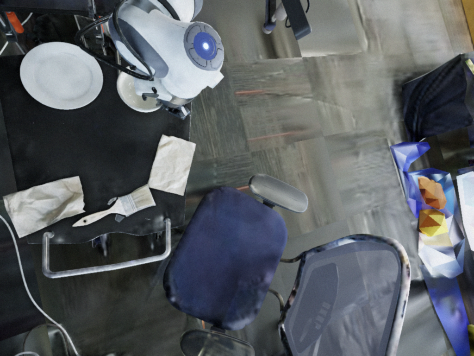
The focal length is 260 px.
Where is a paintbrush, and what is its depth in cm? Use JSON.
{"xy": [135, 200], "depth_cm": 71.6}
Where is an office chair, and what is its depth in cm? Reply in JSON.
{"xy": [334, 296], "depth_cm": 90.8}
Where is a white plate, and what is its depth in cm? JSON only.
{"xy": [68, 72], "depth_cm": 71.2}
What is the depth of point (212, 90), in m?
1.634
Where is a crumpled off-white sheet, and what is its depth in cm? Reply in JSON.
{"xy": [46, 210], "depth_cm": 65.4}
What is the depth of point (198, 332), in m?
0.831
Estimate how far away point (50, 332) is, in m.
1.195
